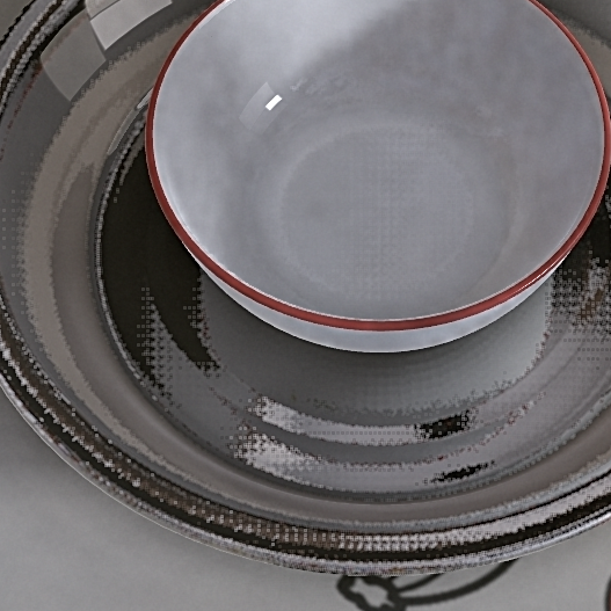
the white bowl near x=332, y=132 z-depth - 274mm
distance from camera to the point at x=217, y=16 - 254mm
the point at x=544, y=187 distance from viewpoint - 258mm
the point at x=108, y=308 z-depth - 263mm
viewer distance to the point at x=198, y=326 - 260mm
